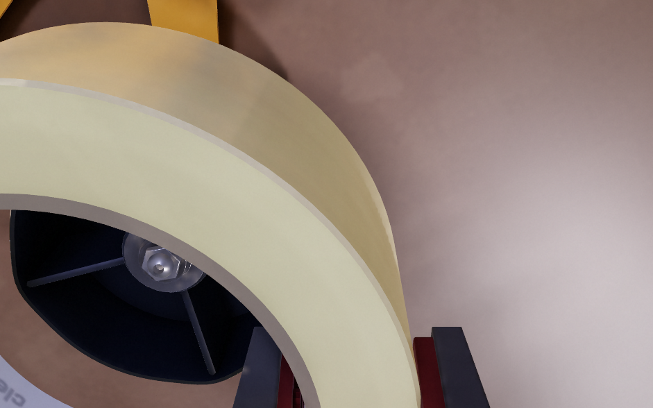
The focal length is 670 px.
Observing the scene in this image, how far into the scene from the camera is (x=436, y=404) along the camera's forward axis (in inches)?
3.68

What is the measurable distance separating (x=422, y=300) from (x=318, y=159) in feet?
0.52

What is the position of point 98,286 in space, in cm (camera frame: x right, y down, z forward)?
(-6.3, 2.3, 18.7)

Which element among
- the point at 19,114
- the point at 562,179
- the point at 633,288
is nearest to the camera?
the point at 19,114

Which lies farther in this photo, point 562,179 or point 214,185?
point 562,179

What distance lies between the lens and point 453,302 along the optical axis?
0.818 feet

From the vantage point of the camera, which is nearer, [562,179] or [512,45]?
[512,45]

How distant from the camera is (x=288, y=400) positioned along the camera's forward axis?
9.4 centimetres

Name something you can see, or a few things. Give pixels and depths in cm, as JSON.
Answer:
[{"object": "cream tape roll", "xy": [176, 177], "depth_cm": 8.3}]

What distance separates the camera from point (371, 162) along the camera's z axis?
0.22 meters

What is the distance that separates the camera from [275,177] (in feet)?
0.27

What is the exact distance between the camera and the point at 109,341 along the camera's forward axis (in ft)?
0.57

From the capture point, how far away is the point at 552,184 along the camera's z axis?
230 mm

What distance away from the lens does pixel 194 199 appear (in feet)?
0.28

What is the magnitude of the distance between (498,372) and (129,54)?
21.2cm

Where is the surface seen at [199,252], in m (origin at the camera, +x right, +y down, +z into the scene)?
(-0.016, 0.006, 0.087)

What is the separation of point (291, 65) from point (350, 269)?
132mm

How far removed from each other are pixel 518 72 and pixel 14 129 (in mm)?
168
